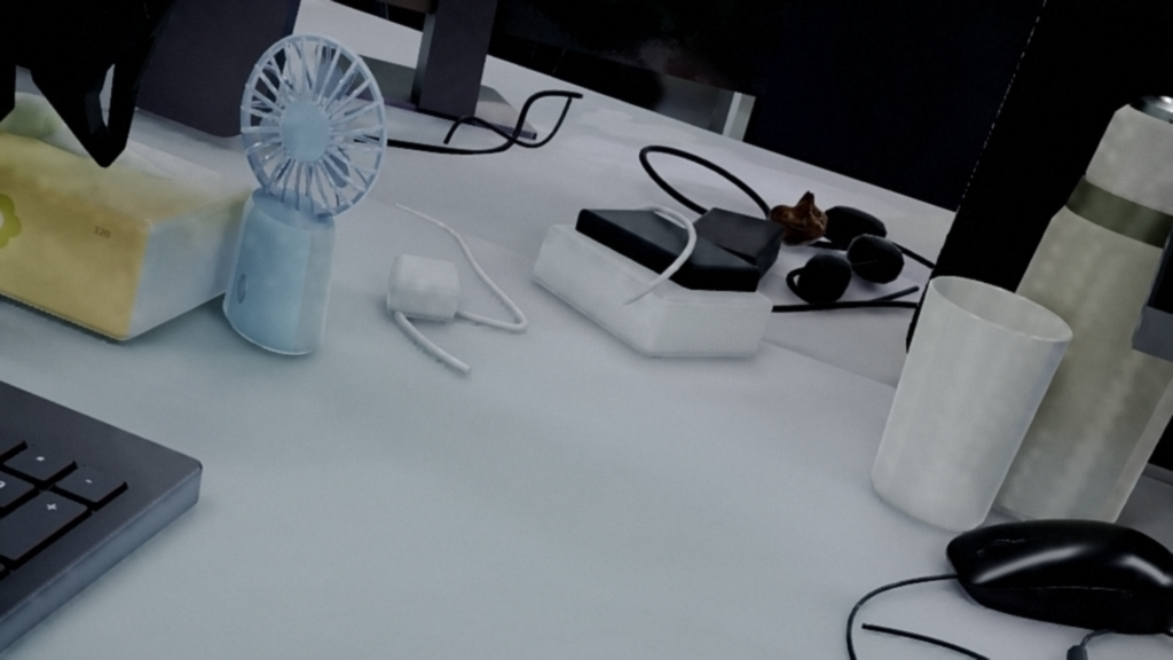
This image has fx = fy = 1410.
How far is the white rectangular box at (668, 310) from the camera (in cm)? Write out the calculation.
Physical size: about 13.3 cm
Opposite edges: (536, 262), (758, 343)
Size in the image = sqrt((758 - 536)^2 + (343 - 262)^2) = 236 px
Distance from the camera = focal length * physical size / size in the image = 1410 * 13.3 / 236 = 79.5 cm
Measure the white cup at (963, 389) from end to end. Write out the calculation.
Physical size: about 11.9 cm
Opposite edges: (905, 514), (1009, 291)
Size in the image = sqrt((1009 - 905)^2 + (514 - 291)^2) = 246 px
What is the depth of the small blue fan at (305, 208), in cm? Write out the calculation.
Physical size: about 13.6 cm
Opposite edges: (293, 353), (321, 34)
Size in the image = sqrt((321 - 293)^2 + (353 - 34)^2) = 320 px
Distance from the camera = focal length * physical size / size in the image = 1410 * 13.6 / 320 = 59.9 cm
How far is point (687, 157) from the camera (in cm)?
113.0
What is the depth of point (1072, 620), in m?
0.575
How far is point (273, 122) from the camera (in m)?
0.605
